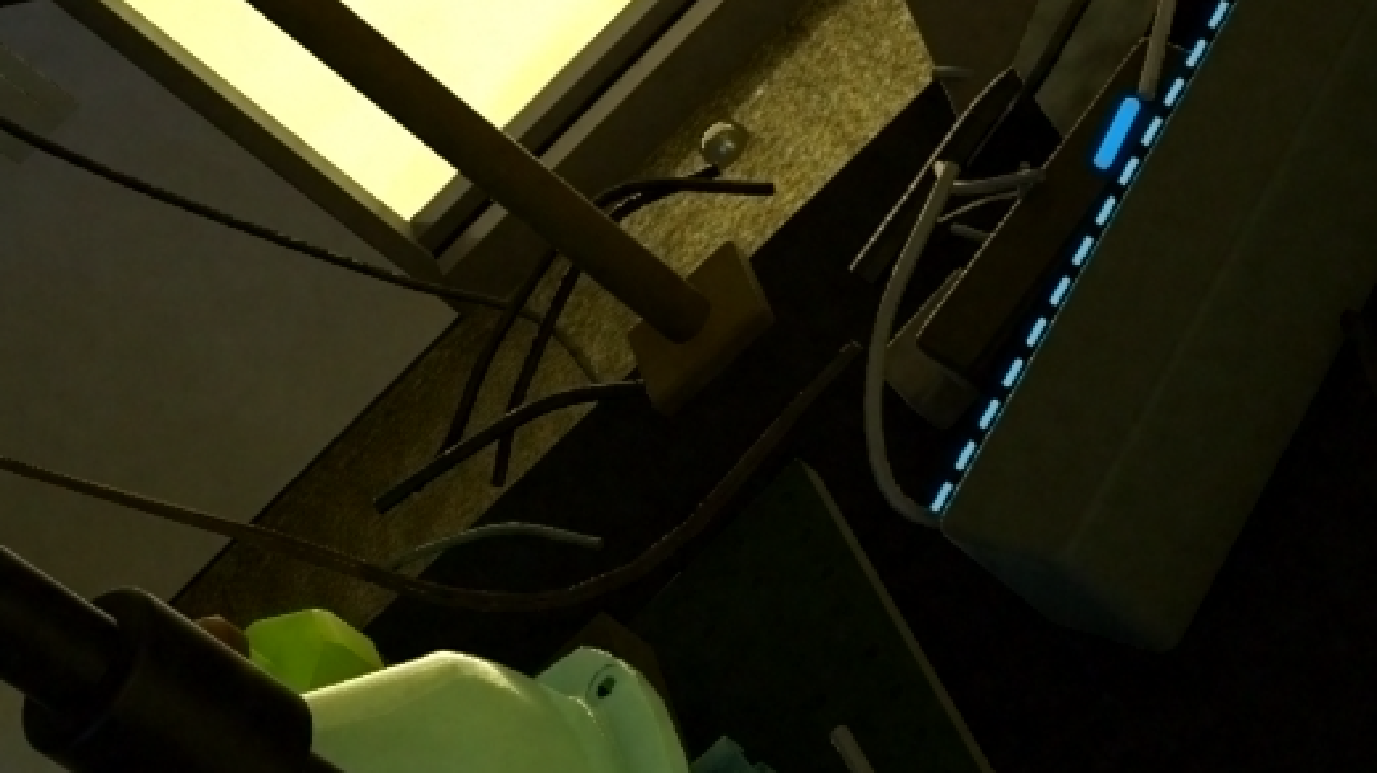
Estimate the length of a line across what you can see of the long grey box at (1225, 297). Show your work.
Physical span ~ 8.8 cm
Opposite edges: (1104, 228), (1334, 359)
Apparent span = sqrt((1334 - 1104)**2 + (359 - 228)**2) = 265 px
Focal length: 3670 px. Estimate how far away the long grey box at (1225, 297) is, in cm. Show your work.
Distance from the camera = focal length * physical span / apparent span = 3670 * 8.8 / 265 = 121.9 cm
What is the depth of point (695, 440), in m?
1.436
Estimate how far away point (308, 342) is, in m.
3.105
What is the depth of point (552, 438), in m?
2.941
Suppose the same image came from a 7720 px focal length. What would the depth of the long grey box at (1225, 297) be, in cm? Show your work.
Distance from the camera = focal length * physical span / apparent span = 7720 * 8.8 / 265 = 256.4 cm
